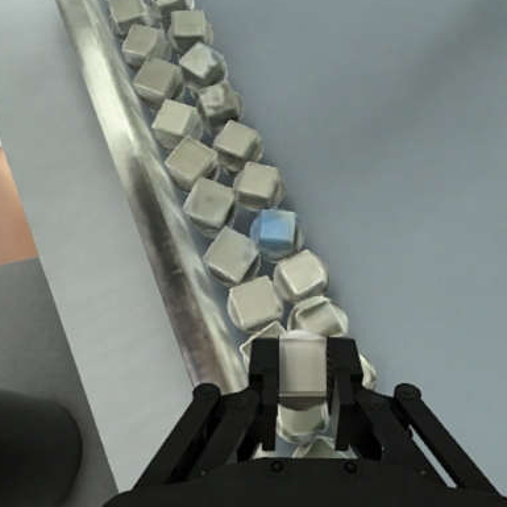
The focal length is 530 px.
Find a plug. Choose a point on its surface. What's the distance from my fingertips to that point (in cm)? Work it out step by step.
Where the fingertips would meet: pixel (301, 349), depth: about 17.2 cm
Plug: pixel (311, 269), depth: about 24.3 cm
Ahead = object depth - fingertip depth = 24.3 - 17.2 = 7.1 cm
Right of the fingertips: about 0.8 cm
Down from the fingertips: about -2.4 cm
Straight-line distance = sqrt(ahead^2 + right^2 + down^2) = sqrt(7.1^2 + 0.8^2 + (-2.4)^2) = 7.5 cm
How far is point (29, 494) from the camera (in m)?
0.471
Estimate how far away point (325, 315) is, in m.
0.236
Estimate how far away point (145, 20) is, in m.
0.297
